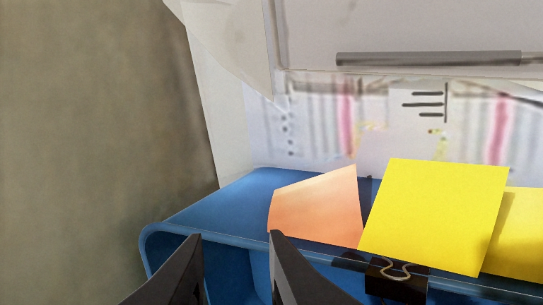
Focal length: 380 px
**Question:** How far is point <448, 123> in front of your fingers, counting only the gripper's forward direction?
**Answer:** 0.095 m

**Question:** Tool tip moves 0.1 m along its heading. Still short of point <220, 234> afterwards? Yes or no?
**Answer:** no

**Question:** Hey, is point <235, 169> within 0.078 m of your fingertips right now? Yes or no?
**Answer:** no

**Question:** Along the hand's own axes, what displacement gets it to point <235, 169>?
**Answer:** 0.003 m left; 0.066 m down; 0.165 m forward

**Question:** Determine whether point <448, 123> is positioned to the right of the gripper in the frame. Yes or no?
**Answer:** yes

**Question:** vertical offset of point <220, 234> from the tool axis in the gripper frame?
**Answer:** 0.042 m down

